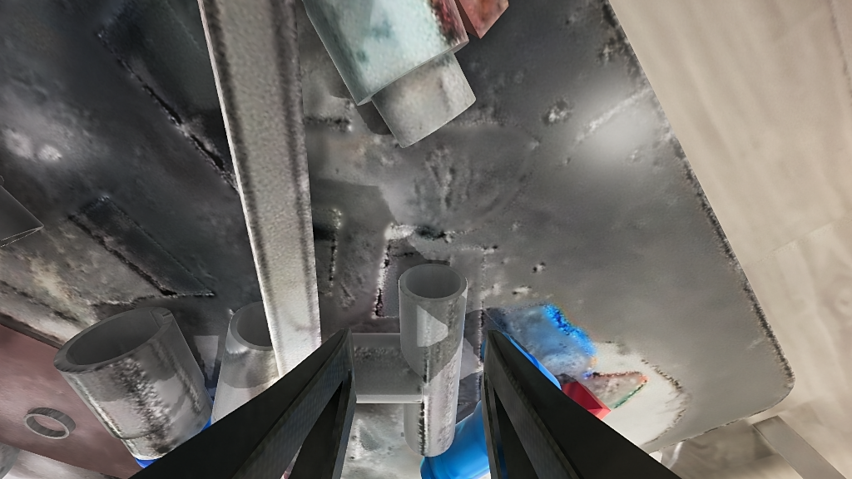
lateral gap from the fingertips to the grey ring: Left 7.9 in.
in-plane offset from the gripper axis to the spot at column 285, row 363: Left 1.9 in, down 0.7 in.
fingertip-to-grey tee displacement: Right 0.2 in, up 0.0 in, forward 0.2 in.
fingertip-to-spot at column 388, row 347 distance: 1.0 in.
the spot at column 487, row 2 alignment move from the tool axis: Right 0.7 in, up 3.6 in.
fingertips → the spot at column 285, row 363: 2.1 in.
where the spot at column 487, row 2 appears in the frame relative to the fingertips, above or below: Above.
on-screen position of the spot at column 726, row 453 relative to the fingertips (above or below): Below.
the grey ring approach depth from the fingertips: 1.1 in.
